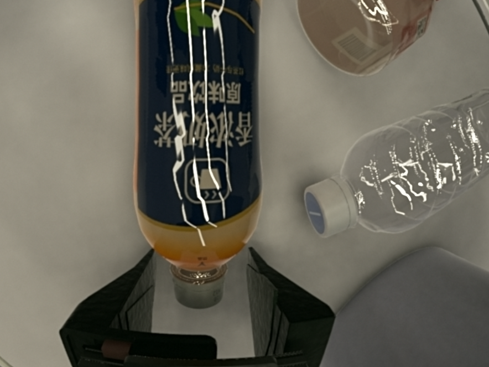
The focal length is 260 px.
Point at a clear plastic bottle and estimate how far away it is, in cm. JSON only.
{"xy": [427, 154], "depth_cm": 10.6}
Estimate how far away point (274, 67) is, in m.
0.155
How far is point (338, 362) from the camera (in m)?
0.152
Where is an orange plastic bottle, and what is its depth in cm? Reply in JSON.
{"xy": [208, 16], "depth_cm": 9.1}
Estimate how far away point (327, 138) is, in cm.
16.4
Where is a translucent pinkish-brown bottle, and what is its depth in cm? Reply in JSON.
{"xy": [362, 35], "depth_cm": 10.5}
